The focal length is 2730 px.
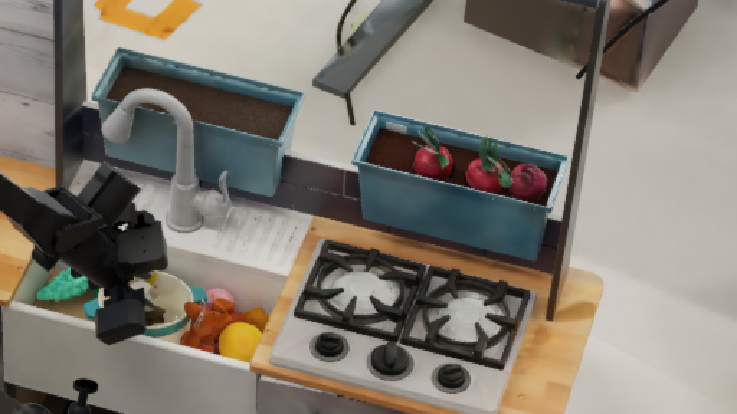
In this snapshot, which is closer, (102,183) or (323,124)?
(102,183)

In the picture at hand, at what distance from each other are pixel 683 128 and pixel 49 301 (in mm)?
1422

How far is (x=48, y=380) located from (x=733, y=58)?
167.2 centimetres

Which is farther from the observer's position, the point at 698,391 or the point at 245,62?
the point at 245,62

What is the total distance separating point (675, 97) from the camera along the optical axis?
4676mm

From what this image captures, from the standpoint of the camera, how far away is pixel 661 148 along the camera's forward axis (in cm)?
458.1

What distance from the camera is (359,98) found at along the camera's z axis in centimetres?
462.8

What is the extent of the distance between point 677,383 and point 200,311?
3.286ft

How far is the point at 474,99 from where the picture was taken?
15.229ft

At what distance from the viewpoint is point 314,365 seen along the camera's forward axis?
3397 mm

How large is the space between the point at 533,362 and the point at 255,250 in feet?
1.31

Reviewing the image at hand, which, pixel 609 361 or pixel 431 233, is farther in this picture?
pixel 609 361

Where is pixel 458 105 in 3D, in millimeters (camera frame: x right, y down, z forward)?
(153, -172, 4629)

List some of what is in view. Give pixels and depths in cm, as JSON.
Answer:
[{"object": "orange plush toy", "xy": [209, 328], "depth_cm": 349.4}, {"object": "grey faucet", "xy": [180, 217], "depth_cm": 355.5}, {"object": "radish", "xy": [433, 154], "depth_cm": 345.3}, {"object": "stove knob", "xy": [333, 345], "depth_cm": 340.4}, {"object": "tap spout", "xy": [121, 120], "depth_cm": 347.7}]

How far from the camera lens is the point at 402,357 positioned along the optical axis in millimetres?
3399

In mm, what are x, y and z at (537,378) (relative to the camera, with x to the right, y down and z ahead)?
(212, 216, 3422)

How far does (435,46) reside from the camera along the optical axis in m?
4.73

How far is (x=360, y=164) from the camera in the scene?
3446 millimetres
